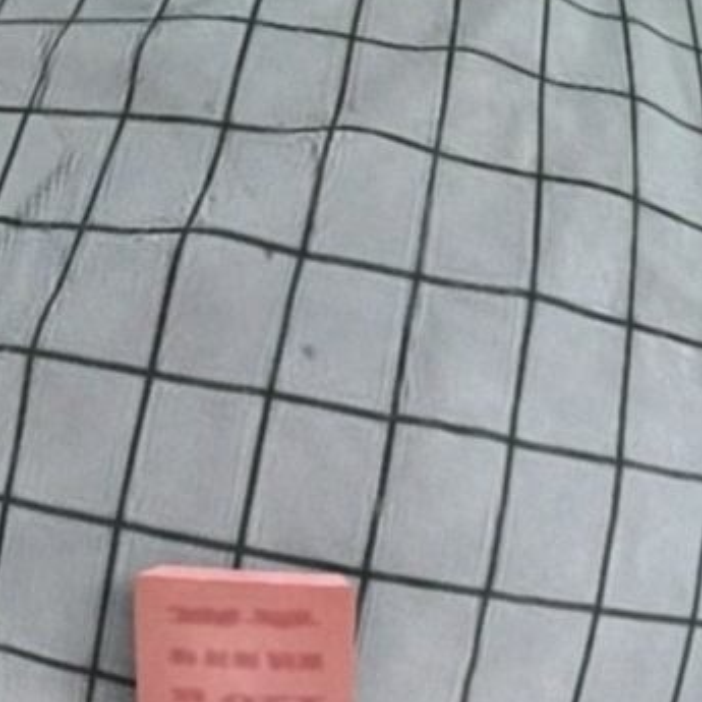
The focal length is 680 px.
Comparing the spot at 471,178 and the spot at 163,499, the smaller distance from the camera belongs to the spot at 163,499.
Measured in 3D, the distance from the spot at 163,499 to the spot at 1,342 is 0.07 m.
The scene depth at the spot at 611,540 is 0.20 m.
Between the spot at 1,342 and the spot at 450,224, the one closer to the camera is the spot at 1,342.
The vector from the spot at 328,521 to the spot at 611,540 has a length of 0.09 m.
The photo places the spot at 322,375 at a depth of 0.21 m.
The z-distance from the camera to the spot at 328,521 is 0.20 m.
